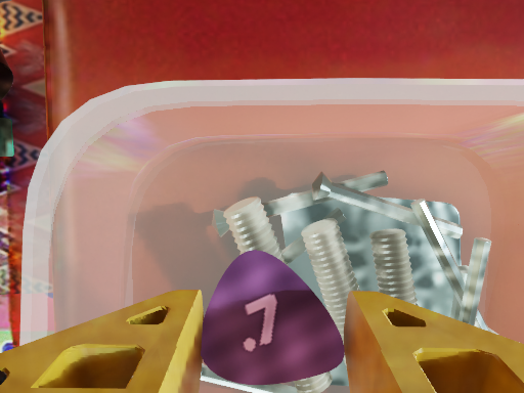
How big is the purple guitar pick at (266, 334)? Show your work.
Physical size ≈ 2.4 cm
Opposite edges: (217, 285), (309, 377)
Apparent size = sqrt((309 - 217)^2 + (377 - 285)^2) = 130 px
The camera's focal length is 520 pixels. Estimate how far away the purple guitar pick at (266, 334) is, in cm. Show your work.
Depth = focal length * physical size / apparent size = 520 * 2.4 / 130 = 9.6 cm
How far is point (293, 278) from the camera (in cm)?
9.7
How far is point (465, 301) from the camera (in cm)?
11.9
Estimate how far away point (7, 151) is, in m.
0.947
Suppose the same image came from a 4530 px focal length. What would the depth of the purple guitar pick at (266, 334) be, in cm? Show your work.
Depth = focal length * physical size / apparent size = 4530 * 2.4 / 130 = 83.6 cm
